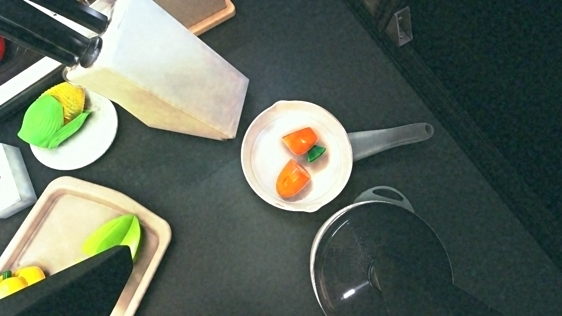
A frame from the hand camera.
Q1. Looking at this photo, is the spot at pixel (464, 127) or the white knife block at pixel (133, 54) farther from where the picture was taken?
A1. Probably the spot at pixel (464, 127).

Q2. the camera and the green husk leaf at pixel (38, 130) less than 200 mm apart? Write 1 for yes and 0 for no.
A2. 0

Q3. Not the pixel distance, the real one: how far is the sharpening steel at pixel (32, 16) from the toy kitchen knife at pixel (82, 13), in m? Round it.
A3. Approximately 0.03 m.

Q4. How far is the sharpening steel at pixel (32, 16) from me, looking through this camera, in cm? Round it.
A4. The camera is 15 cm from the sharpening steel at pixel (32, 16).

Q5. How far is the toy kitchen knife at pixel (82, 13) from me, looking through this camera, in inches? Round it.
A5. About 7 in from the camera.

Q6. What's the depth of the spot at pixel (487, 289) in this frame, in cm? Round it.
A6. The camera is 26 cm from the spot at pixel (487, 289).

